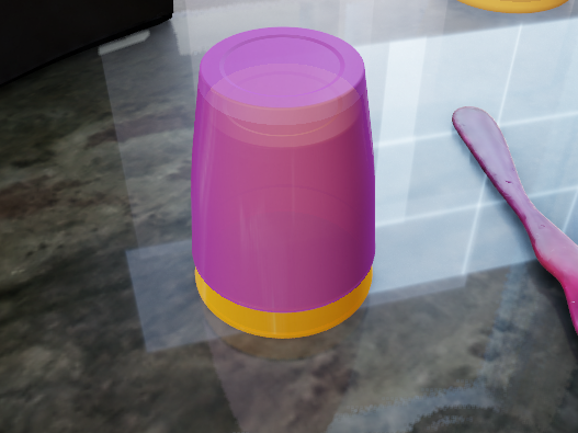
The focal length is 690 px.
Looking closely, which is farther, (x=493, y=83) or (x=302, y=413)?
(x=493, y=83)

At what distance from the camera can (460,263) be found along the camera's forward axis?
29.4 cm

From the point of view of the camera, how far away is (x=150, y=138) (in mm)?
363

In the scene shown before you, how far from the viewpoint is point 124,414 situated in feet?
0.788

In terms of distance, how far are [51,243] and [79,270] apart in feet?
0.075

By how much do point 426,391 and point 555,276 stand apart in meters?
0.078

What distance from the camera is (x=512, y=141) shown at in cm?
36.1

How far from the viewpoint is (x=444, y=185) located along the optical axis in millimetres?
334

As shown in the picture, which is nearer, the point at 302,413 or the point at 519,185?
the point at 302,413

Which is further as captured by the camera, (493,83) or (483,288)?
(493,83)

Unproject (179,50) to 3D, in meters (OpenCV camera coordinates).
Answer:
(-0.070, -0.106, 0.435)

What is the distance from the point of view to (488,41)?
444 mm

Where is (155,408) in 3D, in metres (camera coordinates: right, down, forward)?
(-0.047, 0.067, 0.242)

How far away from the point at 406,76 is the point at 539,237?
0.154 m

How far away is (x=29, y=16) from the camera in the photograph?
41.6 cm

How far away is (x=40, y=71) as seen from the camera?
416 mm

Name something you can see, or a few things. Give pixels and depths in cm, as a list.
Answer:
- purple pink cup [298, 239]: 23.4 cm
- orange cup [256, 321]: 26.1 cm

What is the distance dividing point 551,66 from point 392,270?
0.685ft
